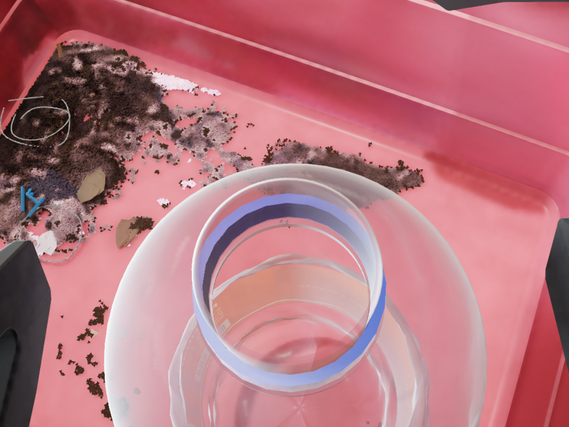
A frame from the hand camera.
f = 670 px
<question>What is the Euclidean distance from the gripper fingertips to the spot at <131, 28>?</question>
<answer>44.6 cm</answer>
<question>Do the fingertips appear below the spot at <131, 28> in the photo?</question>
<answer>yes</answer>
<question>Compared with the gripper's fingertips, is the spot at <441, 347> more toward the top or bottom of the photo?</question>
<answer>bottom</answer>
